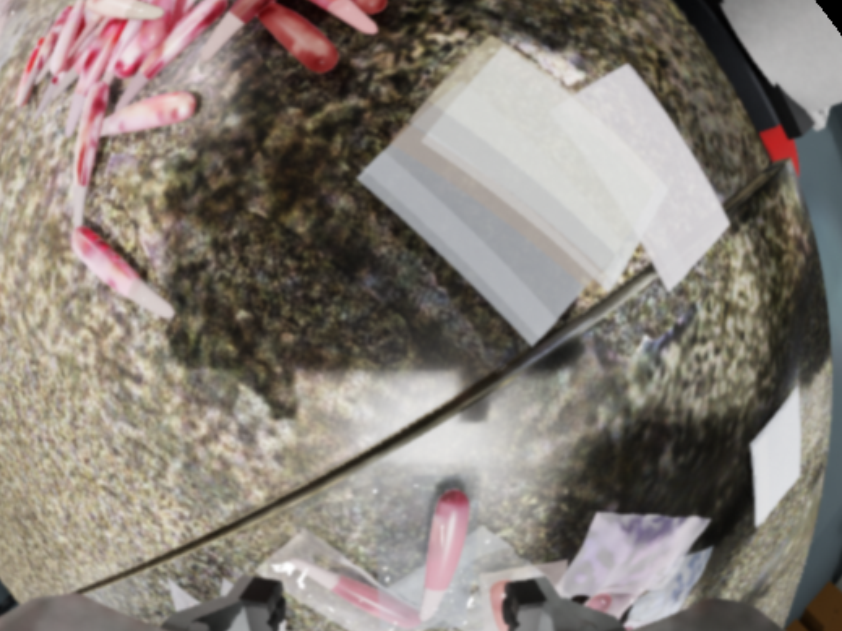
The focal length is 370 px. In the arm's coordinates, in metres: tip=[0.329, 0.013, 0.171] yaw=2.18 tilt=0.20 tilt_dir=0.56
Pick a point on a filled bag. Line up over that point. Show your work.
Filled bag: pixel (425, 510)
Going straight down, the gripper lands at: (396, 493)
Gap right in the picture ≈ 0.015 m
Gap up in the picture ≈ -0.007 m
Picture right, in the arm's axes = (cos(yaw), sin(yaw)) = (cos(2.18), sin(2.18)) = (-0.572, 0.820)
Picture up, in the arm's axes = (-sin(yaw), cos(yaw)) = (-0.820, -0.572)
Move = gap right × picture right + gap up × picture up = 0.015 × (-0.572, 0.820) + (-0.007) × (-0.820, -0.572) = (-0.003, 0.016) m
Target = tip + move = (0.329, 0.013) + (-0.003, 0.016) = (0.326, 0.029) m
Length of the move = √((-0.003)² + 0.016²) = 0.016 m
Lined up already (within 0.02 m)? 0.016 < 0.02, so yes
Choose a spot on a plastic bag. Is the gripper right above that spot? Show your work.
Plastic bag: pixel (489, 115)
Going straight down, the gripper lands at: (396, 493)
Gap right in the picture ≈ 0.044 m
Gap up in the picture ≈ 0.187 m
Picture right, in the arm's axes = (cos(yaw), sin(yaw)) = (cos(2.18), sin(2.18)) = (-0.572, 0.820)
Picture up, in the arm's axes = (-sin(yaw), cos(yaw)) = (-0.820, -0.572)
Move = gap right × picture right + gap up × picture up = 0.044 × (-0.572, 0.820) + 0.187 × (-0.820, -0.572) = (-0.179, -0.071) m
Target = tip + move = (0.329, 0.013) + (-0.179, -0.071) = (0.150, -0.058) m
Length of the move = √((-0.179)² + (-0.071)²) = 0.193 m
Lined up (within 0.02 m)? 0.193 ≥ 0.02, so no
